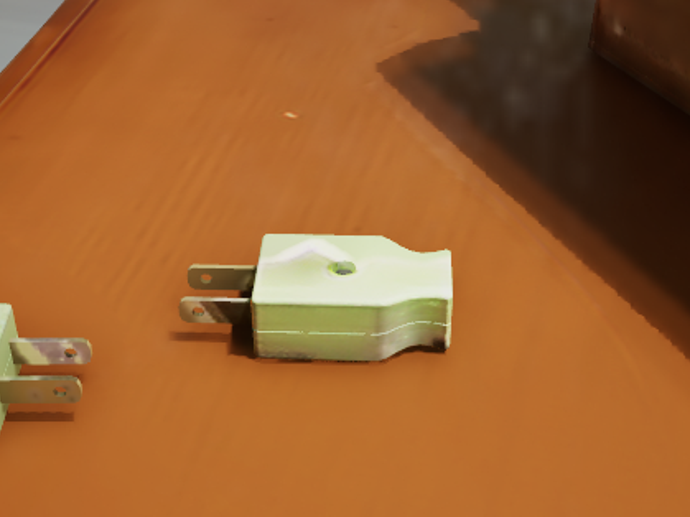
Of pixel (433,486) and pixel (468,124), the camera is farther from pixel (468,124).
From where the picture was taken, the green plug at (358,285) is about 26.6 centimeters away.
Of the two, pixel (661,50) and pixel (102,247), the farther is pixel (661,50).
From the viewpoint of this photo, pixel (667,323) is 28.1 centimeters away.
